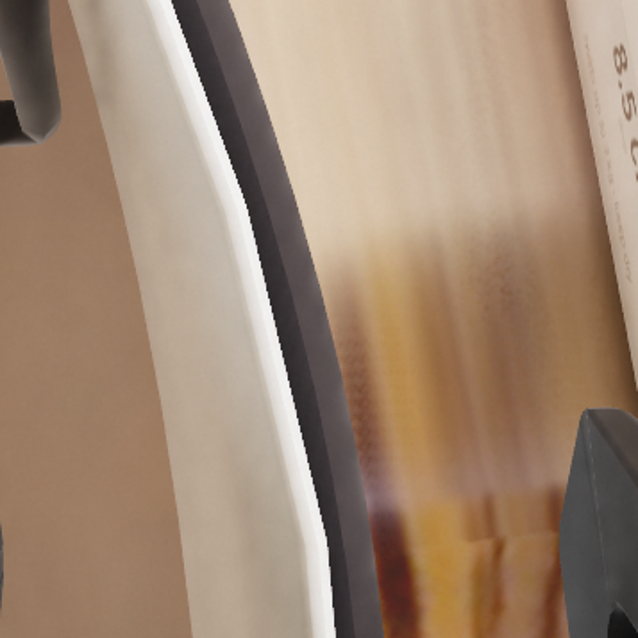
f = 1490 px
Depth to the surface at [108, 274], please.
372mm
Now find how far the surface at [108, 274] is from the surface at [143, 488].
55mm
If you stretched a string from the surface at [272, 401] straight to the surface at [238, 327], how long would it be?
8mm
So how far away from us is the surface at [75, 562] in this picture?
373mm
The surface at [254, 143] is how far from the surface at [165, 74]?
9mm
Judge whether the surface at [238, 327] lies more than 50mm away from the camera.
yes
